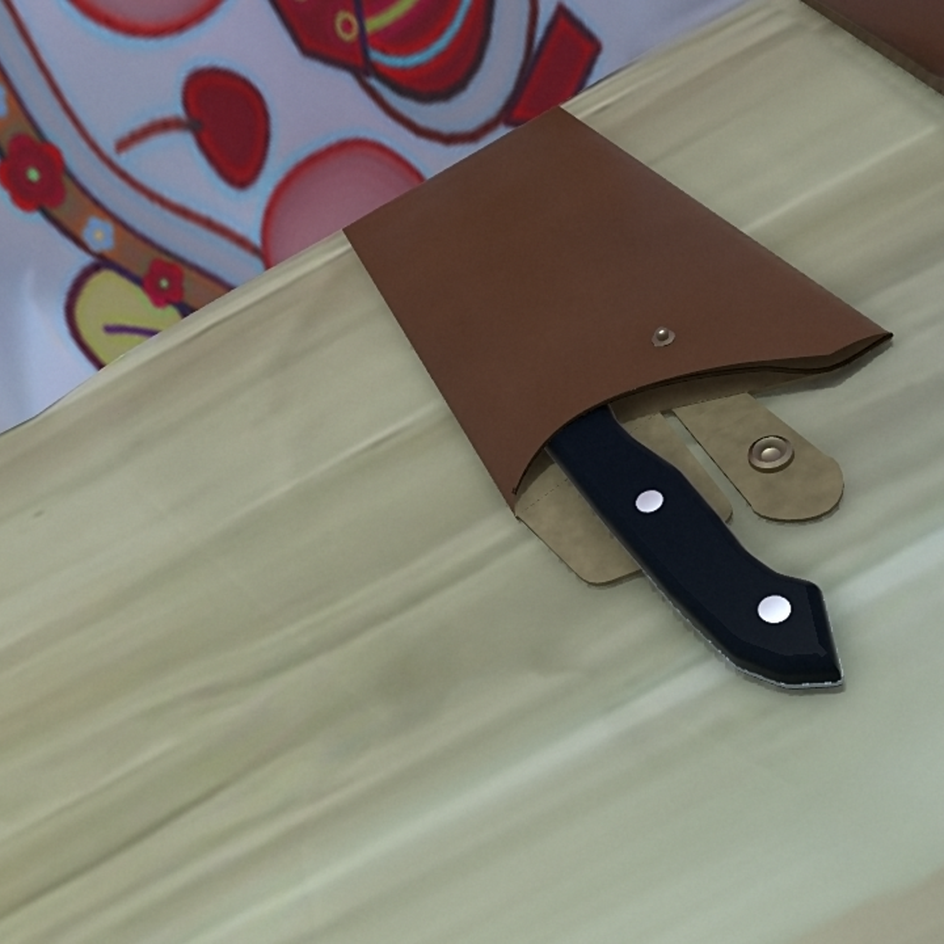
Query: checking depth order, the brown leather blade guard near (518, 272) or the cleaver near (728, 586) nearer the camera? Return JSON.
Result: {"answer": "cleaver"}
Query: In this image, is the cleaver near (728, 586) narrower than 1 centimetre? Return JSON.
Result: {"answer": false}
